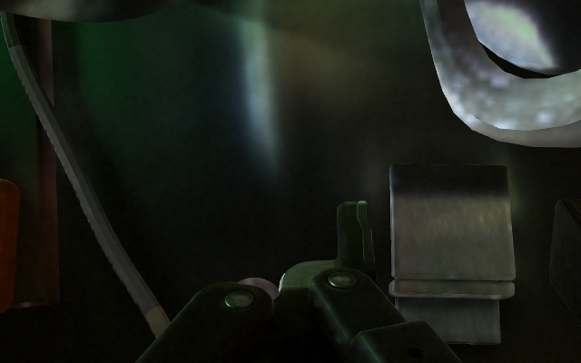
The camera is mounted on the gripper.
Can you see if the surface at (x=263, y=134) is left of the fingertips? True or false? True.
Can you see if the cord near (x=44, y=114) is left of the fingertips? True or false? True.
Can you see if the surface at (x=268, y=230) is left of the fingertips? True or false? True.
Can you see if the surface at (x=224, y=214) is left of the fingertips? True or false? True.
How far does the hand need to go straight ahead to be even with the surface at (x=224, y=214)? About 3.1 cm along the axis.
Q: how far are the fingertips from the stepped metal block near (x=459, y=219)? approx 1.8 cm
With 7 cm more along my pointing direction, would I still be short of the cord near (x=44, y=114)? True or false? False.
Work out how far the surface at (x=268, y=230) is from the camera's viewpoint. 20.1 cm from the camera.
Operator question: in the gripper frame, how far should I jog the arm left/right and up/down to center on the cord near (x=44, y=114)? You'd move 11.0 cm to the left and 2.1 cm up.
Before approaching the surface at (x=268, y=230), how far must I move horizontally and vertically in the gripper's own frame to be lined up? Aligning the claw with the surface at (x=268, y=230) in the tool frame takes 4.8 cm to the left and 1.3 cm down.
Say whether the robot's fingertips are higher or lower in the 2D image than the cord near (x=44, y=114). The robot's fingertips are lower in the 2D image.
